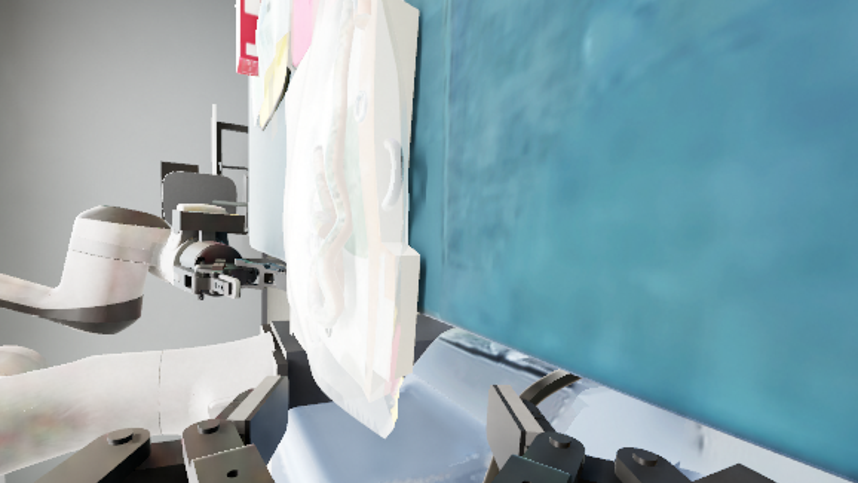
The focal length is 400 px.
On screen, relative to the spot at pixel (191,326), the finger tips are lower.
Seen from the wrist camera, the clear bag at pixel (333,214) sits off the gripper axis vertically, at 7.2 cm up.
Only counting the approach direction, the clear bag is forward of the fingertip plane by 6.4 cm.
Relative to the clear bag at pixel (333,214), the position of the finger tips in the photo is lower.
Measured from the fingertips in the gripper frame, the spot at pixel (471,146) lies 3.2 cm to the right, 9.6 cm up and 1.6 cm forward.
